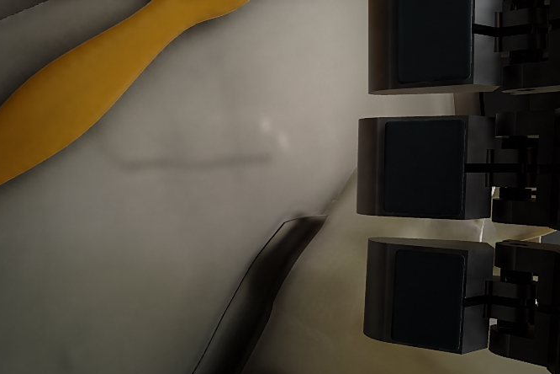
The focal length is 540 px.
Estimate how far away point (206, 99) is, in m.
0.19
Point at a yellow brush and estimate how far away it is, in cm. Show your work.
Location: (57, 109)
Edge pixels: (51, 61), (98, 120)
Size in pixels = √((98 − 51)² + (120 − 61)²) = 75 px
True size ≈ 2.0 cm
Distance from the camera = focal length × true size ÷ size in pixels = 540 × 2.0 ÷ 75 = 14.4 cm
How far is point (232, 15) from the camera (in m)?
0.18
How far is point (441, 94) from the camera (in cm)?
26.3
